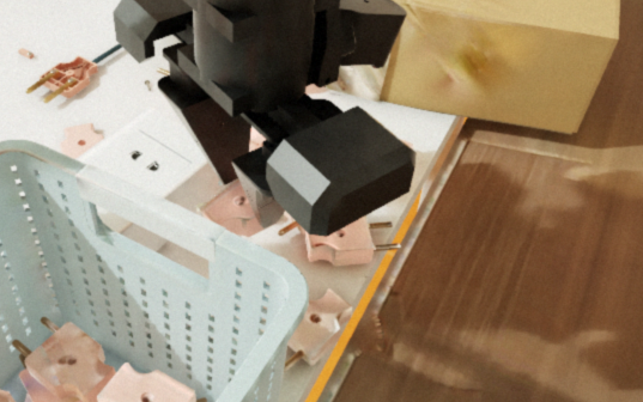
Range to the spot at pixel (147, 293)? 40.4 cm
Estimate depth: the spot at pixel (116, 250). 39.3 cm
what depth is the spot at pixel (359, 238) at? 51.3 cm
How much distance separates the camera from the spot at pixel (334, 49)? 37.4 cm
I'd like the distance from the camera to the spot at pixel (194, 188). 51.6 cm
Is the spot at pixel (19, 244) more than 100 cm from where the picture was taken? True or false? False
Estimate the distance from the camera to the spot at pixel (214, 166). 44.1 cm
